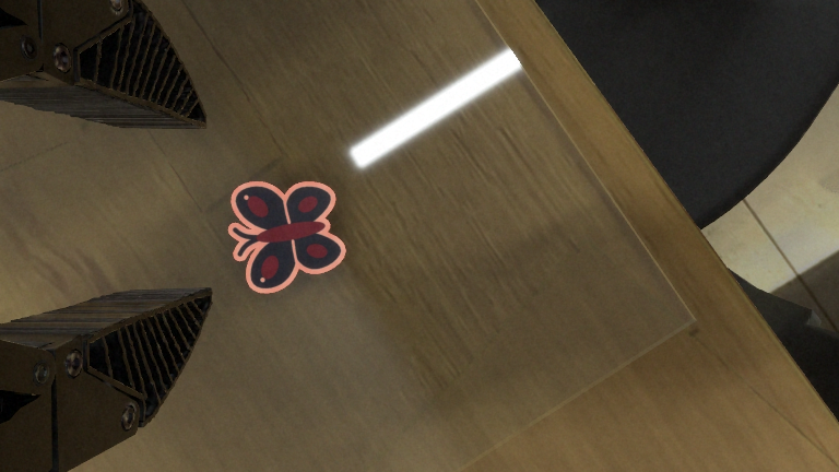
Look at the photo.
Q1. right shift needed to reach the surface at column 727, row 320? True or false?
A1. true

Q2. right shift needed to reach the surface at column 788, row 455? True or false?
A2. true

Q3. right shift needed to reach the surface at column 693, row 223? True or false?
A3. true

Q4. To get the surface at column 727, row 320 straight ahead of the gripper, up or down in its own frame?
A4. In gripper coordinates, the vertical direction toward the surface at column 727, row 320 is down.

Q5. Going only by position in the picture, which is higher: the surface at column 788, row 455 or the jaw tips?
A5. In the picture, the jaw tips appear higher than the surface at column 788, row 455.

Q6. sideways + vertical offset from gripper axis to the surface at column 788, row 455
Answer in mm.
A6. To line the gripper up with the surface at column 788, row 455 in its own frame, it should move 186mm to the right and 76mm down.

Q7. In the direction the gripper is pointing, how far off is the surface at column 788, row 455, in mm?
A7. Counting only the direction the gripper points, the surface at column 788, row 455 is ahead of the jaw tips by 26mm.

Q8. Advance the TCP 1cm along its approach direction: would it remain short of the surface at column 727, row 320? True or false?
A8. true

